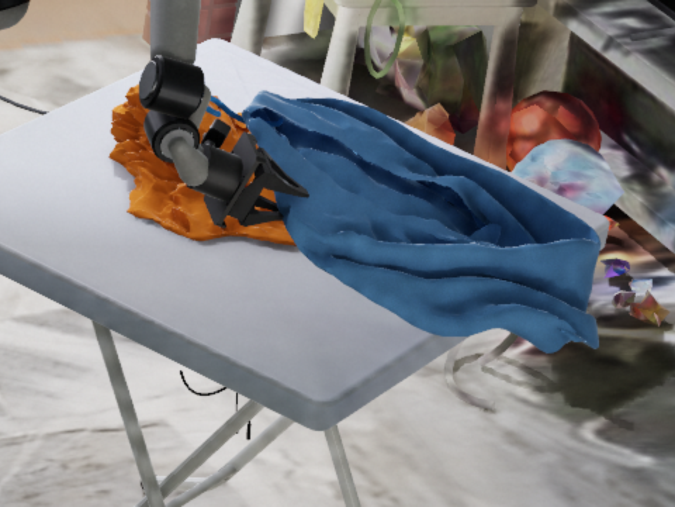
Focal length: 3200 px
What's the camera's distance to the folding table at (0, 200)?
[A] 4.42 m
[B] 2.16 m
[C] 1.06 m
[A] 4.42 m
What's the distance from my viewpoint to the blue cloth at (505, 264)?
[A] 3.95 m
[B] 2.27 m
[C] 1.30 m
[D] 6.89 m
[A] 3.95 m
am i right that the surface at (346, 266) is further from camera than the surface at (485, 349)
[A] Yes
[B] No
[B] No
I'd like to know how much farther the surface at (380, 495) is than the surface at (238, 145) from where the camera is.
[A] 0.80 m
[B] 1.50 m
[B] 1.50 m
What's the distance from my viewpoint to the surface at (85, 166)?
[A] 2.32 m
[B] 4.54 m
[B] 4.54 m
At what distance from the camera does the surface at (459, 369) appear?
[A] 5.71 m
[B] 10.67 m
[A] 5.71 m
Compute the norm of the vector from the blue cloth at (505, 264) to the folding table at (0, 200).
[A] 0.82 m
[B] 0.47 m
[A] 0.82 m
